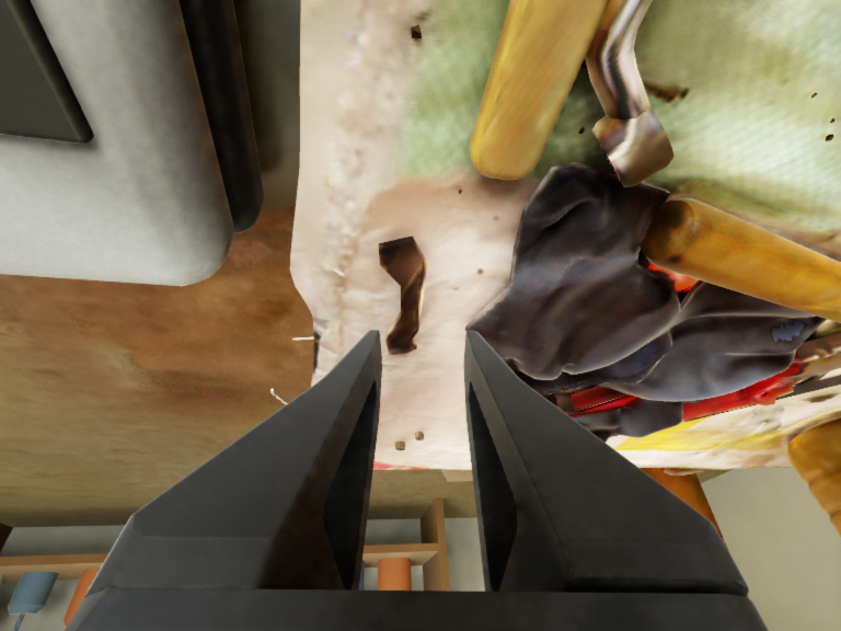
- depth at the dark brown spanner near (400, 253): 14.0 cm
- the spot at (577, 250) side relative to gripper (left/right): right
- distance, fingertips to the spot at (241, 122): 28.7 cm
